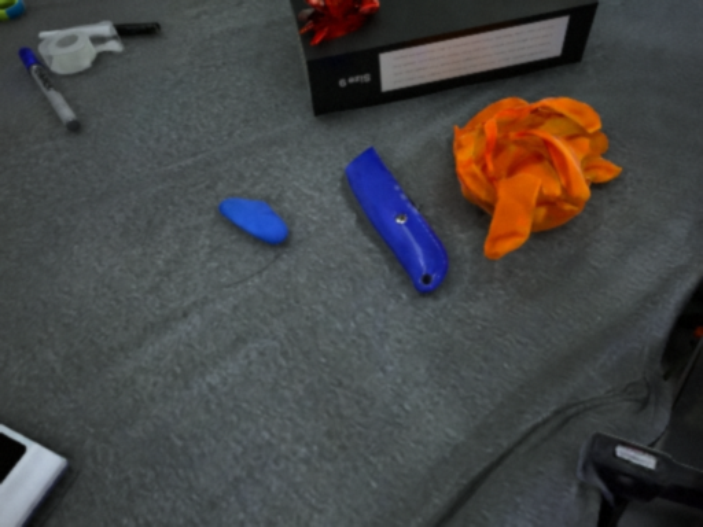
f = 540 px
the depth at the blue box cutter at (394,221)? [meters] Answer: 0.371 m from the camera.
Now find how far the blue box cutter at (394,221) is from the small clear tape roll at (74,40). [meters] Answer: Somewhere around 0.429 m.
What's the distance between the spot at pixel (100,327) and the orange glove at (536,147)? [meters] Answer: About 0.325 m.
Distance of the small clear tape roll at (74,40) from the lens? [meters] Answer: Estimated at 0.564 m.
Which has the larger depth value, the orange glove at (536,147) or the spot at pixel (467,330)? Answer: The orange glove at (536,147) is farther.
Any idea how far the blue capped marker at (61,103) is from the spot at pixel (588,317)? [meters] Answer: 0.487 m
